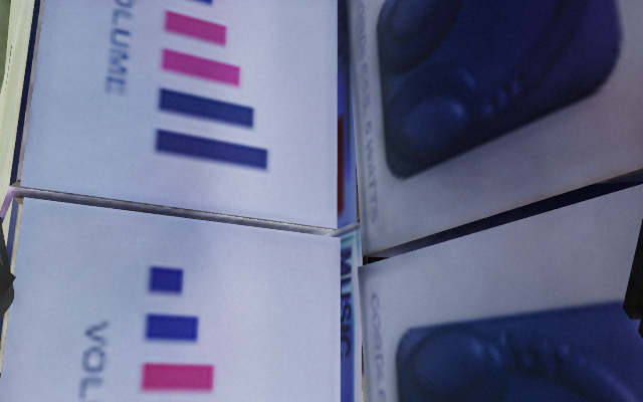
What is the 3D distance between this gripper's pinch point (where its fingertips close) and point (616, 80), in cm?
8.8

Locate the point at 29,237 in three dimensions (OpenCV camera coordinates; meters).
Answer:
(-0.069, 0.009, 0.163)

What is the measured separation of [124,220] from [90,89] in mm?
36

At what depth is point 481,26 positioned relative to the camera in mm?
167

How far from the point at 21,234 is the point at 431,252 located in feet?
0.328

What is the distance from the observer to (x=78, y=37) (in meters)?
0.180

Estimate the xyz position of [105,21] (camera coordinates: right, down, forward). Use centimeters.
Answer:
(-5.8, -4.8, 18.5)

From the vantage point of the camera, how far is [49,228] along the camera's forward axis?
0.542ft

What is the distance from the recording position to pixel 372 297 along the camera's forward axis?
19.7cm

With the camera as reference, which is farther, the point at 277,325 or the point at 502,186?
the point at 277,325

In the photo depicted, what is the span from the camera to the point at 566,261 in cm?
13.6

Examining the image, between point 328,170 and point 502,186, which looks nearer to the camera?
point 502,186

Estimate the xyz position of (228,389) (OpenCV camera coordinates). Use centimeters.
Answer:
(-2.4, 4.9, 17.7)

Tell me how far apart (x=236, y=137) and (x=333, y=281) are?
5.0cm

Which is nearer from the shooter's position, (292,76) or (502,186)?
(502,186)

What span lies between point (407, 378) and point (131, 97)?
0.342ft

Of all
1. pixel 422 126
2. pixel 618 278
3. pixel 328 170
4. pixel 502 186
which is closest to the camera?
pixel 618 278

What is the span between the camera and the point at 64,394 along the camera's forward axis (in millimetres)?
158

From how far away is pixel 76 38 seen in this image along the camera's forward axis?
0.590 ft

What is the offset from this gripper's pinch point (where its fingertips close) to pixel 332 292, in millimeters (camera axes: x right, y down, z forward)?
(3, 23, 130)

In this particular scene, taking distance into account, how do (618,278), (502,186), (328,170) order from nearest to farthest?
(618,278), (502,186), (328,170)

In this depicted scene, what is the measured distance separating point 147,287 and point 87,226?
2.1cm

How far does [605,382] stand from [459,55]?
8.6 cm

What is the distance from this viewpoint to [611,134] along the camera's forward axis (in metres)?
0.131

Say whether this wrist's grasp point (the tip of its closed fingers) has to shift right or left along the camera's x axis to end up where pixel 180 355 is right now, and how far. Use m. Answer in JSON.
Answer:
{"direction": "left", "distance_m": 0.036}

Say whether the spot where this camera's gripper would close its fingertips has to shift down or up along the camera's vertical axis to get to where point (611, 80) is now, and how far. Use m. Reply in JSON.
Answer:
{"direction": "up", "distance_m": 0.027}

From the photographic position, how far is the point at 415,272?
18.0 centimetres
